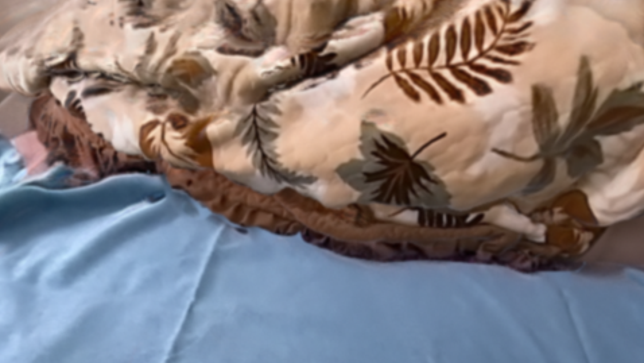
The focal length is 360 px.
In this picture, how far from the camera is pixel (148,62)? Tell me briefly. About 0.512 metres.
i need the depth for pixel (85,61)
Answer in a sentence. It's about 0.529 metres away.
How much distance separates the camera from pixel (588,224)? Answer in a sentence. The camera is 0.533 metres from pixel (588,224).
